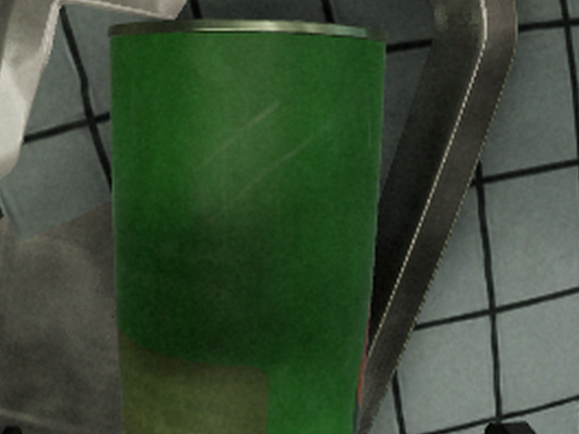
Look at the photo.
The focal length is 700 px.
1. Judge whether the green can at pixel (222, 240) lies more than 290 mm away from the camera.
No
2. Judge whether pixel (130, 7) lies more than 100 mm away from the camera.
Yes
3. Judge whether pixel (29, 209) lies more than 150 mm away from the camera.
Yes
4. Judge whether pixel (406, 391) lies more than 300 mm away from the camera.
No
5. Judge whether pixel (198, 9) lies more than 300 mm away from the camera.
No
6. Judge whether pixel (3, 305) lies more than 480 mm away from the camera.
No
